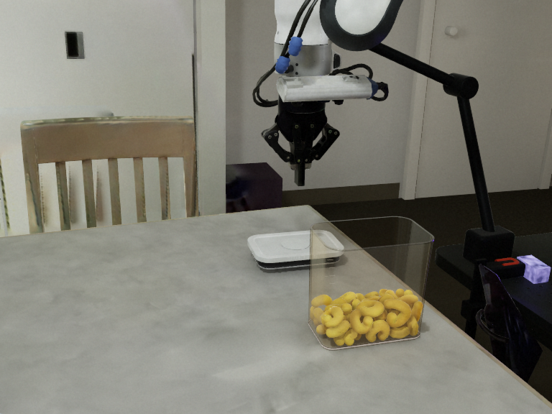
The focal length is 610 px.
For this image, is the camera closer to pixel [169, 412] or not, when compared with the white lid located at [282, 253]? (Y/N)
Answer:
Y
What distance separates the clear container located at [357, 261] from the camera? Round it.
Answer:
78cm
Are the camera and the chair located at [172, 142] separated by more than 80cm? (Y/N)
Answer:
Y
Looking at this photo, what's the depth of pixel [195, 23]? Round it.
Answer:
250cm
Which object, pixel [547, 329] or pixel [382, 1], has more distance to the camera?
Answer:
Pixel [547, 329]
